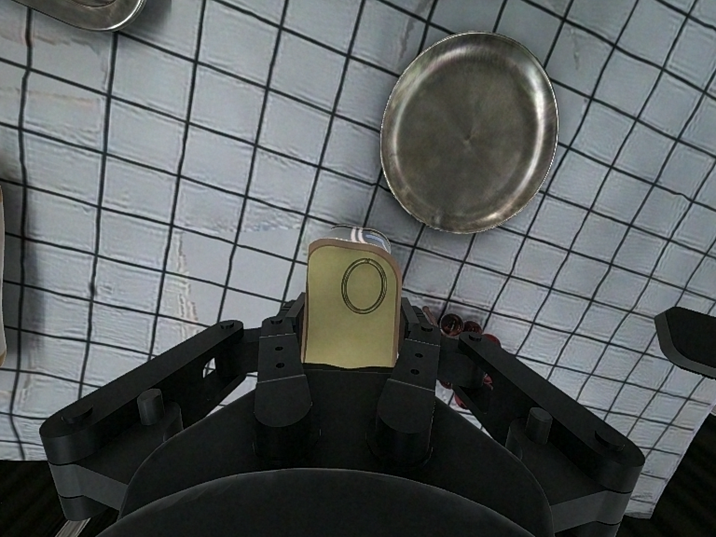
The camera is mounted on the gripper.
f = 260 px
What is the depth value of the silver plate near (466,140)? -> 205 mm
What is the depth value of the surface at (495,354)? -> 95 mm
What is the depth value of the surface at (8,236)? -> 190 mm
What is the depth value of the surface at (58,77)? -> 169 mm
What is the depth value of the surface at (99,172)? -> 185 mm
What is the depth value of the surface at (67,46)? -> 166 mm
